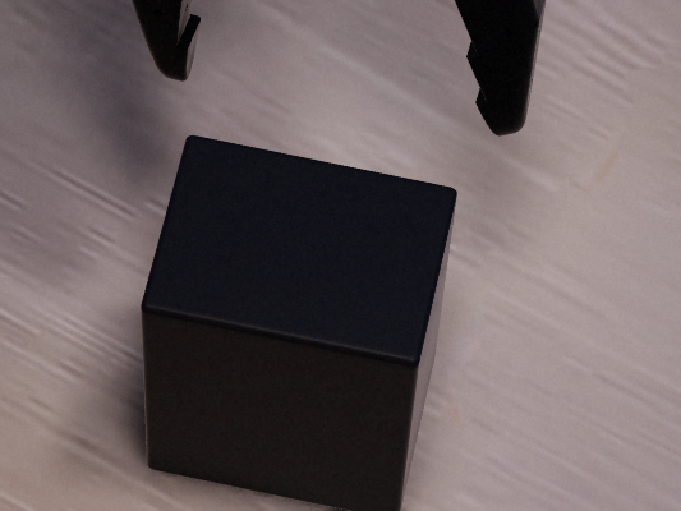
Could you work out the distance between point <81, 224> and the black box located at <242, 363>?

8.8cm

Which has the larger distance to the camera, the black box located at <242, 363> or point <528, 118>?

Point <528, 118>

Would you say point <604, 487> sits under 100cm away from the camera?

Yes

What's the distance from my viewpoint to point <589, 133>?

68.8cm

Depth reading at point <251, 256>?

59.1cm

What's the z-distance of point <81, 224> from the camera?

67.3cm

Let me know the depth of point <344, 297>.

58.8cm

